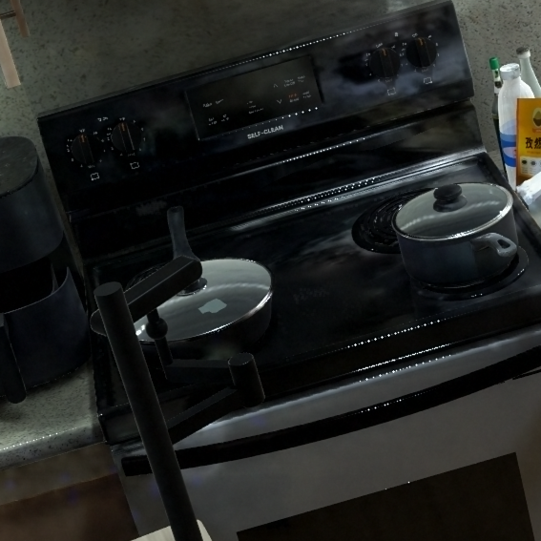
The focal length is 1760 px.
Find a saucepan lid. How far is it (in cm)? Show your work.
Position in the image: (454, 206)
Edge pixels: (393, 225), (510, 195)
Span in pixels = sqrt((510 - 393)^2 + (225 - 195)^2) = 121 px
Actual span: about 18.9 cm
Depth = focal length * actual span / span in pixels = 1760 * 18.9 / 121 = 274.9 cm
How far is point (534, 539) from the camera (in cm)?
284.3
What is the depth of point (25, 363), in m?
2.873
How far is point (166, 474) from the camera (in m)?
2.217
